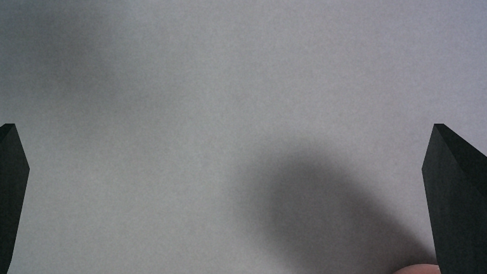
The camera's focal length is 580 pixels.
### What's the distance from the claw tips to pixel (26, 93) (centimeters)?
around 17.9 cm

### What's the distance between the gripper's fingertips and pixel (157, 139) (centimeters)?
around 15.4 cm

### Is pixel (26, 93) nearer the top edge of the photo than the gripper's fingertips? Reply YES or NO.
YES

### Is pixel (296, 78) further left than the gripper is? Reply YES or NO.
NO

